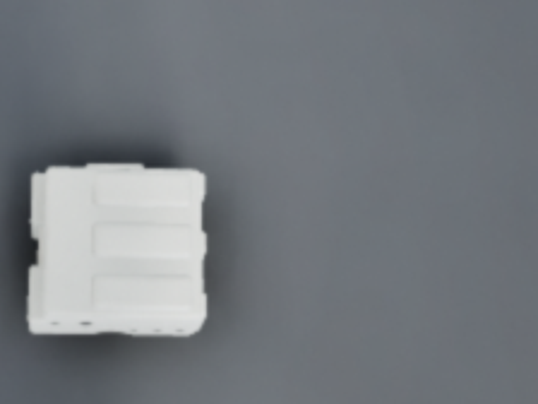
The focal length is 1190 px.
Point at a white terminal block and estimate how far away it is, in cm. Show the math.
Location: (121, 220)
Edges: (117, 164), (117, 333)
Size in the image = 333 - 164 = 169 px
Actual size ~ 2.5 cm
Depth = focal length * actual size / size in the image = 1190 * 2.5 / 169 = 17.6 cm
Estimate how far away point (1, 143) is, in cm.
18.8
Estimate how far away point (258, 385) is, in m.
0.178
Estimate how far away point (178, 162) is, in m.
0.188
